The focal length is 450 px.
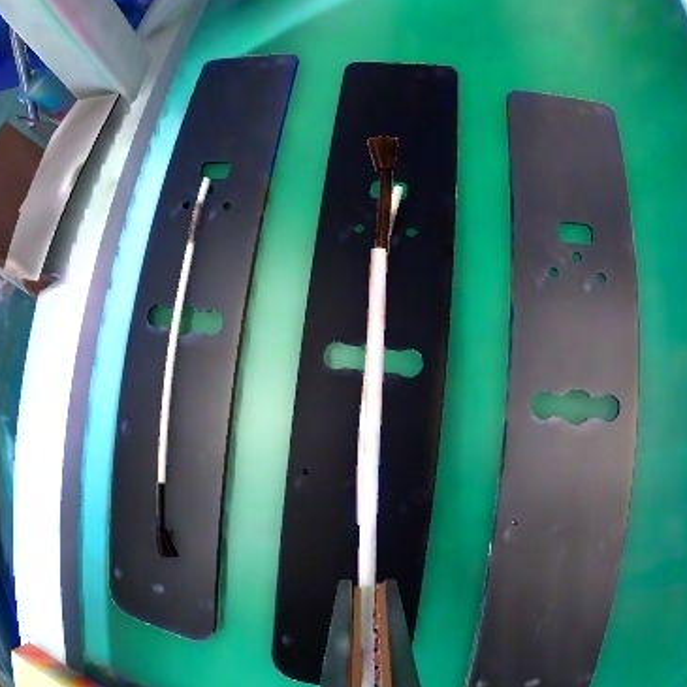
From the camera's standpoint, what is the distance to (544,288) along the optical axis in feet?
0.69

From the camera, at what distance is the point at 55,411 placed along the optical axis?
0.753ft

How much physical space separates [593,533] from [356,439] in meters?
0.13

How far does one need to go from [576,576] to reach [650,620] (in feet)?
0.22

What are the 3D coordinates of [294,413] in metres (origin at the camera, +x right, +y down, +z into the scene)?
(-0.024, 0.035, 0.221)

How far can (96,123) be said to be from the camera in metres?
0.24

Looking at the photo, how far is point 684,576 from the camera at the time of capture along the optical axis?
181 mm

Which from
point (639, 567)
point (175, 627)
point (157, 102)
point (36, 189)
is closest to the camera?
point (639, 567)

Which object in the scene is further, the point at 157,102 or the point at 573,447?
the point at 157,102

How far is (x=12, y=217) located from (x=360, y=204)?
285 millimetres

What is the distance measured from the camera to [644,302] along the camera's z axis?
0.21 meters

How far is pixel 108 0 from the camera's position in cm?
19.3

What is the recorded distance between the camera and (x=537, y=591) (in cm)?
19.0

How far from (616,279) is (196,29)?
1.134 feet

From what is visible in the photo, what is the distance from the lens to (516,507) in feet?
0.65

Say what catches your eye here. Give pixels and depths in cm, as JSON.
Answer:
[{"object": "thin sticks", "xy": [388, 145], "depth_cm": 14.5}, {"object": "black cover", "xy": [181, 593], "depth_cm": 21.5}]

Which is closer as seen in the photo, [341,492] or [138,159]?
[341,492]

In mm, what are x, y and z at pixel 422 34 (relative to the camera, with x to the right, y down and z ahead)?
(52, -206, 248)
